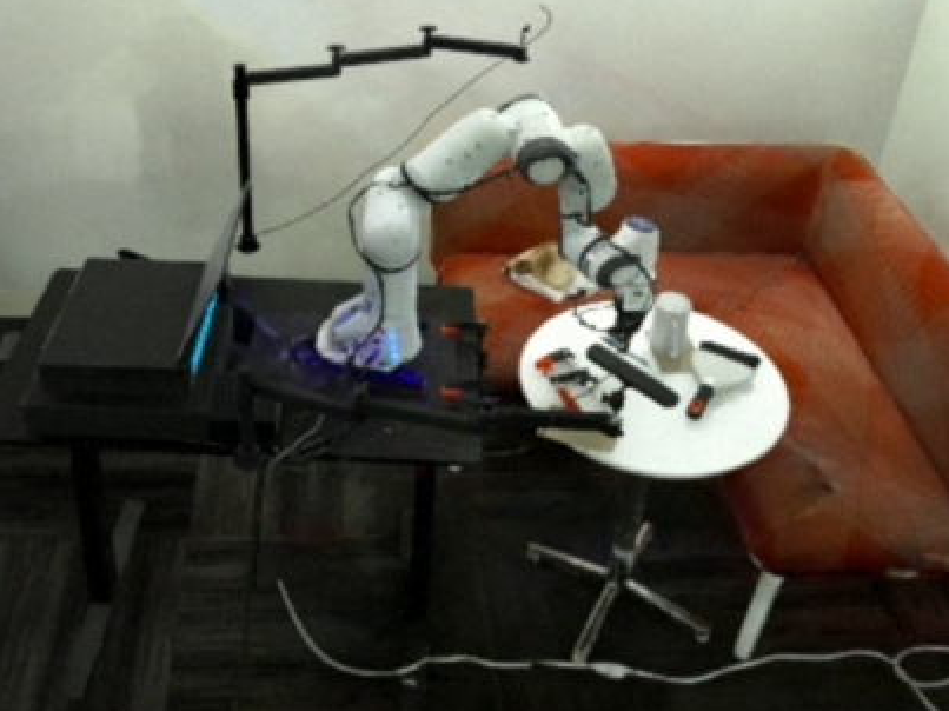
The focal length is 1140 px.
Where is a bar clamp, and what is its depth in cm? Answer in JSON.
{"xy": [559, 380], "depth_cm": 257.2}
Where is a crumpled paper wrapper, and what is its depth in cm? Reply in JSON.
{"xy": [561, 276], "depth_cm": 340.5}
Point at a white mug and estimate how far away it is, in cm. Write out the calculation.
Position in the image: (667, 326)
Edge pixels: (664, 353), (676, 294)
Size in pixels = √((676 − 664)² + (353 − 294)²) = 60 px
Actual size ≈ 14.3 cm
Depth = focal length × actual size / size in pixels = 1140 × 14.3 / 60 = 271.7 cm
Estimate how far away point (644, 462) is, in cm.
237.5
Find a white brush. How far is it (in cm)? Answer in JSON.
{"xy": [709, 363], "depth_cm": 260.9}
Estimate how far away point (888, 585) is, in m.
3.05
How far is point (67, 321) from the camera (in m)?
2.30
